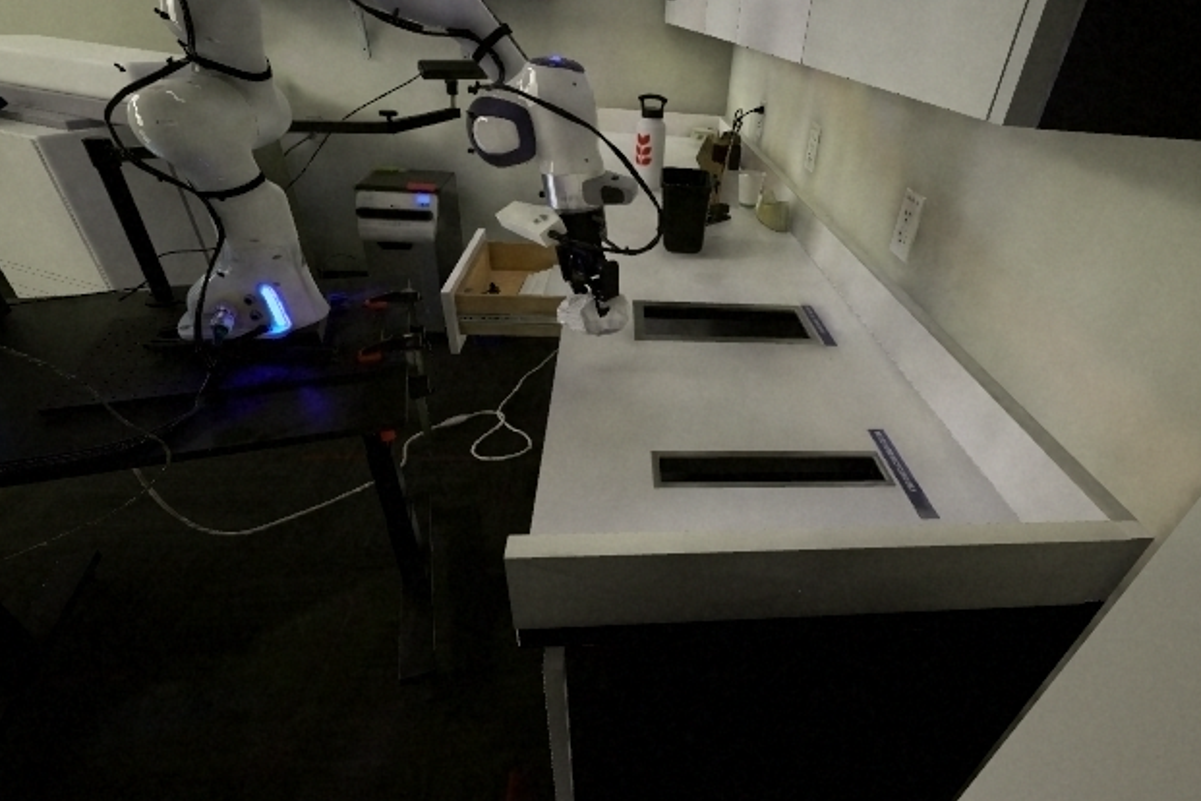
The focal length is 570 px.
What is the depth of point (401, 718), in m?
1.266
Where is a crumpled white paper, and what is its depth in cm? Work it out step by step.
Pixel: (619, 314)
Edge pixels: (557, 310), (632, 315)
Apparent span = √((632 - 557)² + (315 - 310)²) = 75 px
Actual span ≈ 11.7 cm
Distance = focal length · actual span / apparent span = 570 · 11.7 / 75 = 88.9 cm
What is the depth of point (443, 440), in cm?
206.1
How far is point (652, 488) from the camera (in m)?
0.708
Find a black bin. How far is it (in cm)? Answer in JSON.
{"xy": [685, 206], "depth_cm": 132.9}
